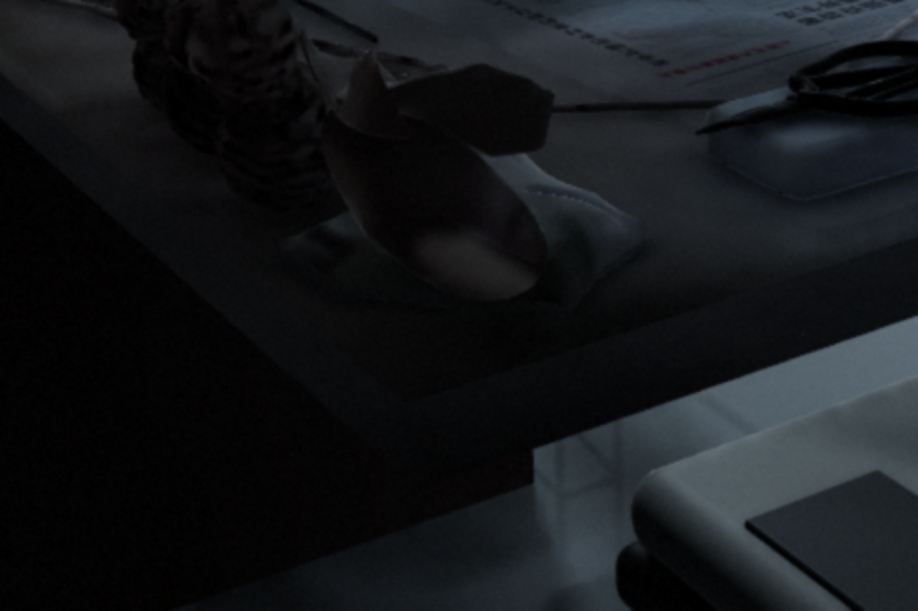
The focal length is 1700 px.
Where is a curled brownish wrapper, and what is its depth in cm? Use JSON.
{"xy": [402, 183], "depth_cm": 66.5}
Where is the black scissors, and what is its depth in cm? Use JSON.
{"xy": [868, 78], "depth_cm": 83.9}
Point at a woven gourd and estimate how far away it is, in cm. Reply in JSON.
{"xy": [255, 66], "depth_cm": 77.4}
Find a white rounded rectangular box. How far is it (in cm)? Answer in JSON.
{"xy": [825, 156], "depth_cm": 78.3}
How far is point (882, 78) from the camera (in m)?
0.841
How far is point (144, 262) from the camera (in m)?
1.608
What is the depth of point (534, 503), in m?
1.872
